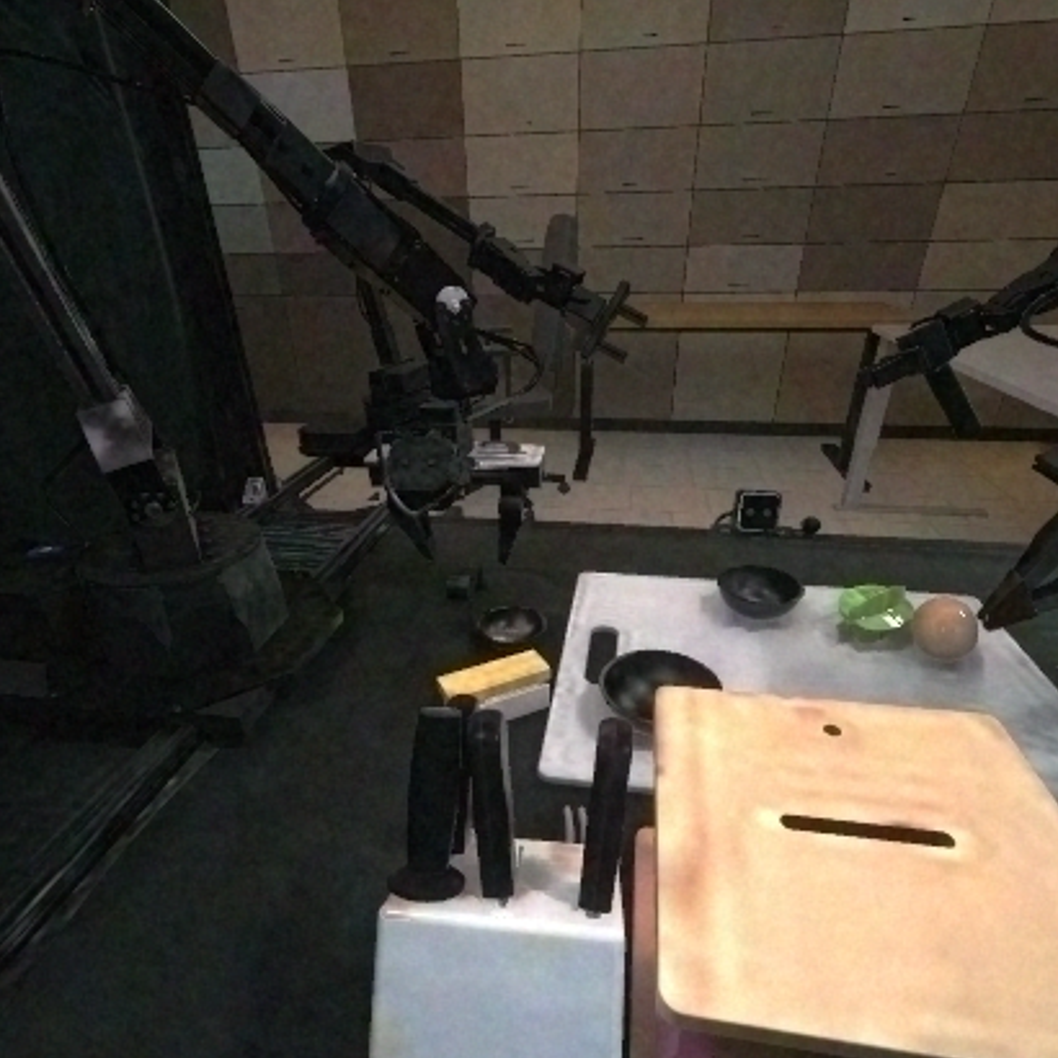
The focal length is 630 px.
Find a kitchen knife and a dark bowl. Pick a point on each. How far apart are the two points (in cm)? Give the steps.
Kitchen knife: pixel (489, 772), depth ≈ 18.4 cm
Dark bowl: pixel (780, 592), depth ≈ 55.6 cm
Gap across the image ≈ 24.5 cm
Depth gap = 55.6 - 18.4 = 37.2 cm
Distance = √(gap across the image² + depth gap²) = √(24.5² + 37.2²) = 44.5 cm
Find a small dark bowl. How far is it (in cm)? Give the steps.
Pixel: (514, 628)
Edge pixels: (478, 628), (546, 628)
Size in pixels = 546 - 478 = 68 px
Physical size ≈ 5.8 cm
Depth = focal length · physical size / size in pixels = 630 · 5.8 / 68 = 53.7 cm
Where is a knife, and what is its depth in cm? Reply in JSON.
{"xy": [605, 858], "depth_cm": 17.8}
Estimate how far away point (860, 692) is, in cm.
45.2
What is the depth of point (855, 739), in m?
0.267
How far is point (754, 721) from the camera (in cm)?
27.8
